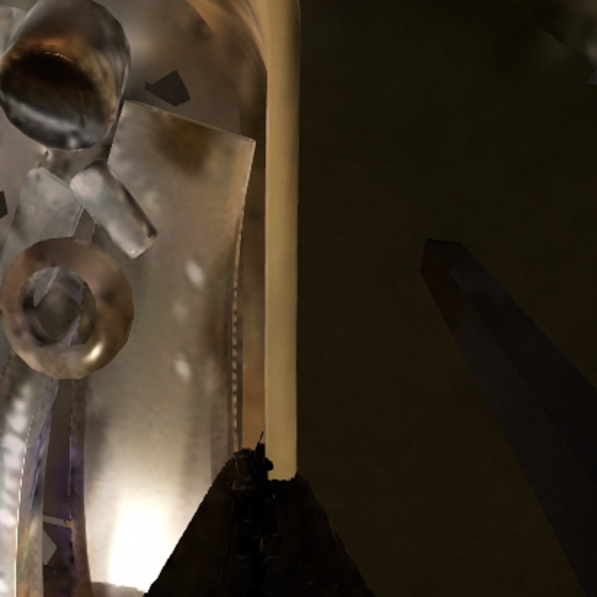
What distance along the pointing axis separates the jaws from the metal ring located at (73, 254)?
=> Around 25 mm to go.
How far left/right must the TCP travel to sit in line with the metal ring located at (73, 254)?
=> Maybe 28 mm left.
Report the metal ring located at (73, 254)'s offset above or below the gripper's aim line in the gripper's frame.
=> Should be 22 mm up.
